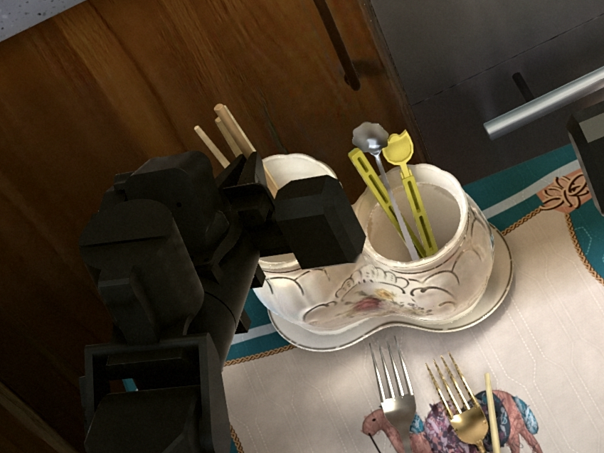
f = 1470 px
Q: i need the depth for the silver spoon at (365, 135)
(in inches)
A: 41.8 inches
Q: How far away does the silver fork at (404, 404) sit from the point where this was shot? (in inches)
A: 44.5 inches
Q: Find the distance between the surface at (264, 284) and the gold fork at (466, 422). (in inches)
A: 7.4 inches
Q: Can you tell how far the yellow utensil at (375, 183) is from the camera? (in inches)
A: 42.4 inches
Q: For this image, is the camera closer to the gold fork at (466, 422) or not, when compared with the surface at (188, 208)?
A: no
